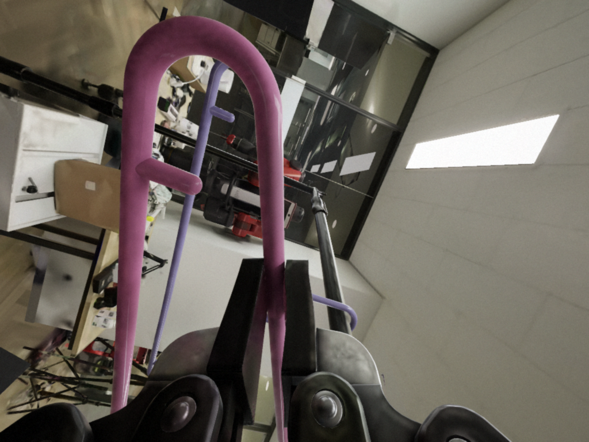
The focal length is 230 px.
**Question:** Check if the pink coat hanger @ 137,147 is closer to camera than the tall thin pole @ 335,286. Write 1 for yes and 0 for no.
**Answer:** 1

**Question:** Check if the purple coat hanger @ 213,82 is closer to camera than point 236,351. Write 1 for yes and 0 for no.
**Answer:** 0

**Question:** Check if point 275,171 is closer to camera than point 213,88. Write 1 for yes and 0 for no.
**Answer:** 1

**Question:** Check if point 359,356 is closer to camera than point 328,239. Write 1 for yes and 0 for no.
**Answer:** 1

**Question:** Check if point 396,415 is closer to camera than point 120,378. Write 1 for yes and 0 for no.
**Answer:** 1

**Question:** Tell me the distance between the tall thin pole @ 335,286 and the pink coat hanger @ 137,147. [mm] Just the number.
**Answer:** 266

**Question:** Distance from point 213,88 to the purple coat hanger @ 213,82? [mm] Just the number.
**Answer:** 4

